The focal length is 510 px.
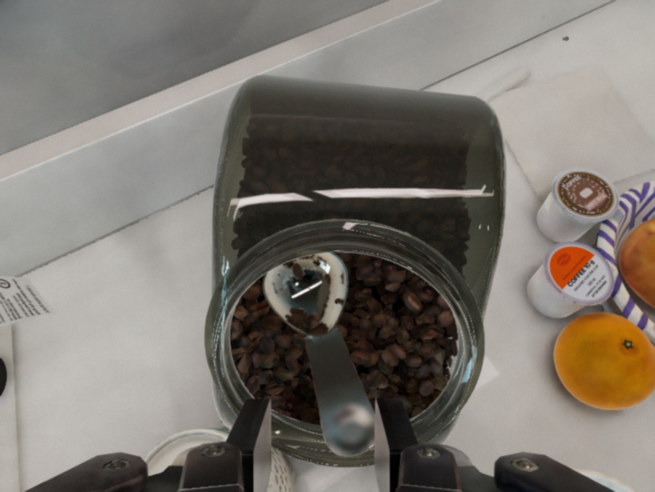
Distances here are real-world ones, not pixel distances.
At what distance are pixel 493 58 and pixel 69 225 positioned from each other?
41.7 cm

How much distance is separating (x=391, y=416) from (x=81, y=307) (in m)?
0.32

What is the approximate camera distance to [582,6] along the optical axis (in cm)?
52.6

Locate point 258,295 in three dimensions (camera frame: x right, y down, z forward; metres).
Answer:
(-0.040, 0.028, 0.295)

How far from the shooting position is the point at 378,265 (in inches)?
12.07

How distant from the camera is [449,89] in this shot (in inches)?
19.35

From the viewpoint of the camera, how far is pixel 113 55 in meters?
0.31

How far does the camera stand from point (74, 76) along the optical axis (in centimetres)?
30.4

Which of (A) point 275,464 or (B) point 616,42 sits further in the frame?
(B) point 616,42

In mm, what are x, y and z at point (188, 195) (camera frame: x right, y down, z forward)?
(-117, -42, 428)

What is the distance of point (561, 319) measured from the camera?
39.4 cm

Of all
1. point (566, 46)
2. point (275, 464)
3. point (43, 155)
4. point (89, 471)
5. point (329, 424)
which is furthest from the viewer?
point (566, 46)

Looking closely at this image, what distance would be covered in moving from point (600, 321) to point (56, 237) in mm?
391

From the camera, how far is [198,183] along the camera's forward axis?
0.42 m

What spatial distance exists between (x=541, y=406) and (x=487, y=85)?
29.8cm

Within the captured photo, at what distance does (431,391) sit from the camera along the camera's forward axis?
0.28 meters

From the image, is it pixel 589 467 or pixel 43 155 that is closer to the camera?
pixel 43 155
